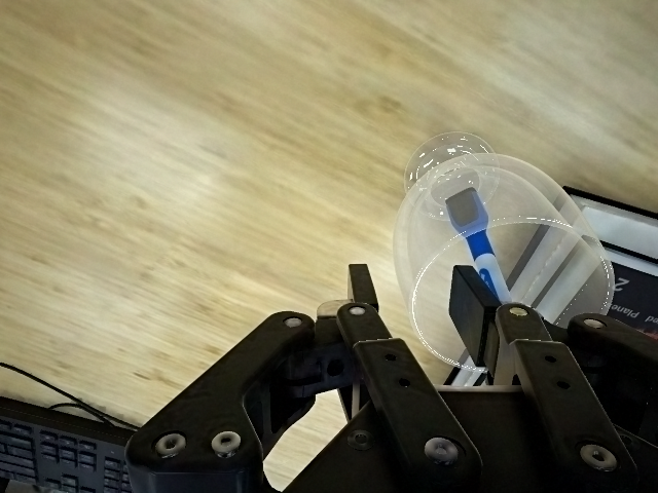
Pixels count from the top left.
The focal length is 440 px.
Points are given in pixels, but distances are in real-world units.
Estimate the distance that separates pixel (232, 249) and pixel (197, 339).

0.10 metres

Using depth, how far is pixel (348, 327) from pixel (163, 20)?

0.23 metres

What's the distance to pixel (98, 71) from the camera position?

0.27 metres

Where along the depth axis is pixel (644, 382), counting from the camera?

0.11 metres

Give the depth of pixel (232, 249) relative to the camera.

0.33 metres

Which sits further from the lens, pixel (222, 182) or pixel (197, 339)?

Pixel (197, 339)

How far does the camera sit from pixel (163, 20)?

0.25 metres

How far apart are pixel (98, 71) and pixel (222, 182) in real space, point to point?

0.10 metres

